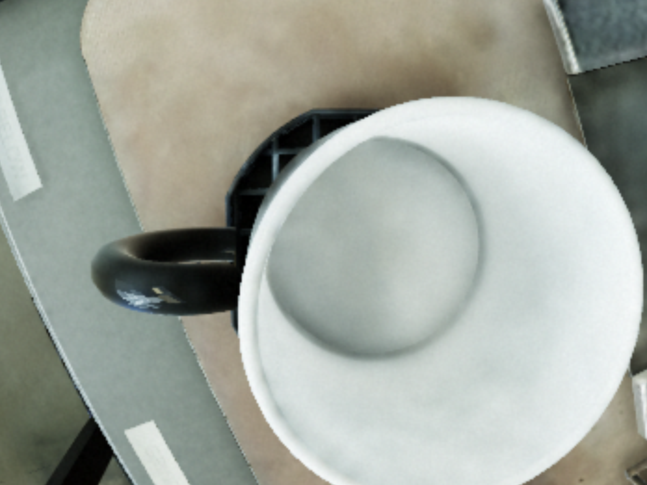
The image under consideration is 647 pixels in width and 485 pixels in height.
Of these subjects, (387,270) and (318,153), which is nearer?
(318,153)

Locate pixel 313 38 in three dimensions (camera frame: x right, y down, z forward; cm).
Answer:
(-0.5, -7.8, 20.3)

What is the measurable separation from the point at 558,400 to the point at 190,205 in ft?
0.482

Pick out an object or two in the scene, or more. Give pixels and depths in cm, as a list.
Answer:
- mug [467, 240]: 19.2 cm

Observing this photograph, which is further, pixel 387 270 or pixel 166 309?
pixel 387 270

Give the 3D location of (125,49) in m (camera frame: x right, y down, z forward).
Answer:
(-0.076, -0.074, 0.197)

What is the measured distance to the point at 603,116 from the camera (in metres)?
0.209

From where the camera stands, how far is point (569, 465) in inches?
9.37

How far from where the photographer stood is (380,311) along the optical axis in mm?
192

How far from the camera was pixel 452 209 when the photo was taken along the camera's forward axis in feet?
0.623

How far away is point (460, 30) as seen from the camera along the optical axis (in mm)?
207

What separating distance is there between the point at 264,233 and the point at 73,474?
865mm

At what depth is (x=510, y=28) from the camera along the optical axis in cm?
20.8

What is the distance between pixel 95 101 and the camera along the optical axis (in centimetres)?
20.3

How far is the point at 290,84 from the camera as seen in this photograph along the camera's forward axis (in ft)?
0.671

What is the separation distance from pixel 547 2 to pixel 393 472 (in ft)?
0.597

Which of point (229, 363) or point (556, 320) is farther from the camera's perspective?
point (229, 363)

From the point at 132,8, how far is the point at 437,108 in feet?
0.506
